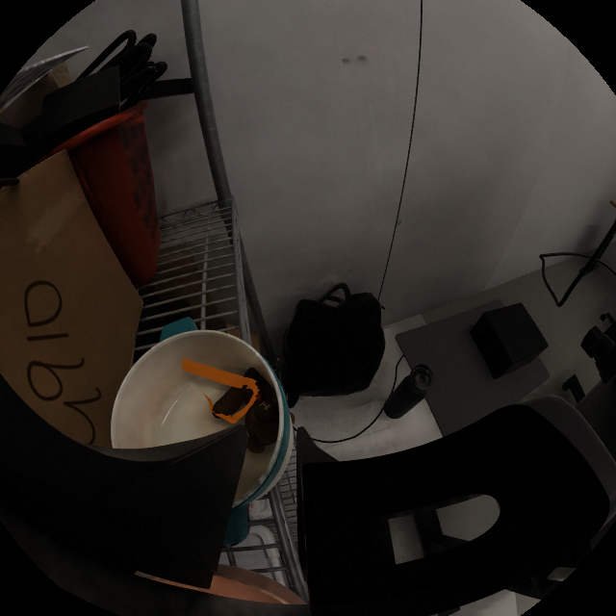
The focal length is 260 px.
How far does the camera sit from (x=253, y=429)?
16.0cm

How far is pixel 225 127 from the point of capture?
0.383 metres

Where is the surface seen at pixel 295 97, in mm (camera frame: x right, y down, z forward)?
(-25, -399, 375)

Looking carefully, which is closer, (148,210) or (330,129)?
(148,210)

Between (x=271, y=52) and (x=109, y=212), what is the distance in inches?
15.34

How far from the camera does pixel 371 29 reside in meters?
0.277

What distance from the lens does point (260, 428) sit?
0.524 ft

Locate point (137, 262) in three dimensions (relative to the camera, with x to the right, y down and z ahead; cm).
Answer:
(-21.2, -5.7, 26.8)

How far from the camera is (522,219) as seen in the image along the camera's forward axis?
86.8 centimetres

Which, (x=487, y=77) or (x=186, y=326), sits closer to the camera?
(x=186, y=326)

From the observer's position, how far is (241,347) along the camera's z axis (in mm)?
169

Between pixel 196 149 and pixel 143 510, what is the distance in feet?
1.743

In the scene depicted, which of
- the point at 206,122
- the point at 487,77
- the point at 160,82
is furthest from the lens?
the point at 487,77

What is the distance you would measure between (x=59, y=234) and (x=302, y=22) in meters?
0.502

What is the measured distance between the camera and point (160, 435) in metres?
0.174

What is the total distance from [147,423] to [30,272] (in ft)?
0.478

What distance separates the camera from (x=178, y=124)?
0.346m
